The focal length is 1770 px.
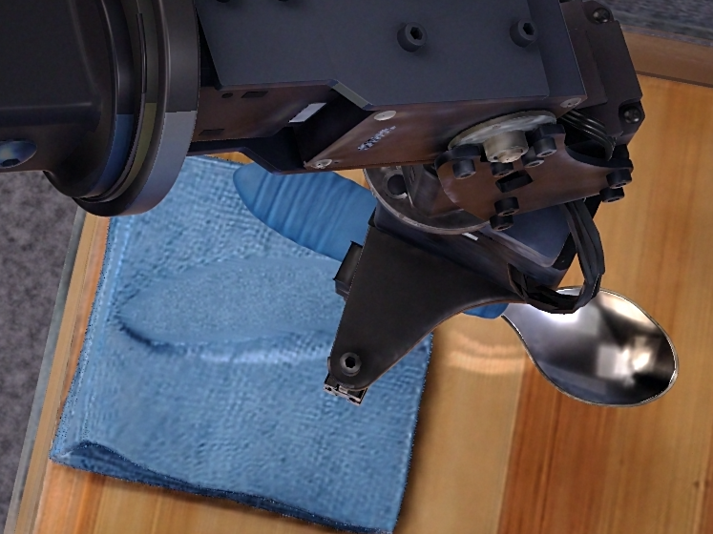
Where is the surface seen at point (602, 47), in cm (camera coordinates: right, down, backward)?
(4.9, -4.4, -35.1)

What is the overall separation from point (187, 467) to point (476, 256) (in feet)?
0.534

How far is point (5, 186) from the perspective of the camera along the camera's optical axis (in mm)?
1185

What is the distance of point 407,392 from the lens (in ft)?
1.789

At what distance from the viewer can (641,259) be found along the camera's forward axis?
0.568m

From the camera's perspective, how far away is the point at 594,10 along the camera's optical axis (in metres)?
0.356

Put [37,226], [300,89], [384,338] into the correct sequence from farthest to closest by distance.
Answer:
[37,226], [384,338], [300,89]

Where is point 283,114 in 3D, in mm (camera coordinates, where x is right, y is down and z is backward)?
(-12, -26, -296)

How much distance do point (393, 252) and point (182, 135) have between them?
0.536ft

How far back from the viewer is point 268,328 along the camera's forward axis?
1.796 feet

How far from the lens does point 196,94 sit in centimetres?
26.1

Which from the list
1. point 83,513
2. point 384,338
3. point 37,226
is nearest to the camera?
point 384,338

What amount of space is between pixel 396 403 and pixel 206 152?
0.252 metres

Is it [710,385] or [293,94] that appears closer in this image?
[293,94]

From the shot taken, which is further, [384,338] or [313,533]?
[313,533]

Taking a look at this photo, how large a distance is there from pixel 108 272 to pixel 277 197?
0.089 metres

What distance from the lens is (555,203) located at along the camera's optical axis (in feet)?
1.212

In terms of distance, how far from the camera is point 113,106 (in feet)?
0.857

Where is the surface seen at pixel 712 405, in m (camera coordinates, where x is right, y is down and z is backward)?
(0.112, 0.044, -0.558)

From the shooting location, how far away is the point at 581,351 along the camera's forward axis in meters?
0.499

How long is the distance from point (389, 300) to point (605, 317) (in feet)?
0.334

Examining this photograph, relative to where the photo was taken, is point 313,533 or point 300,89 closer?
point 300,89

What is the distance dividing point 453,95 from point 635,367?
219 mm
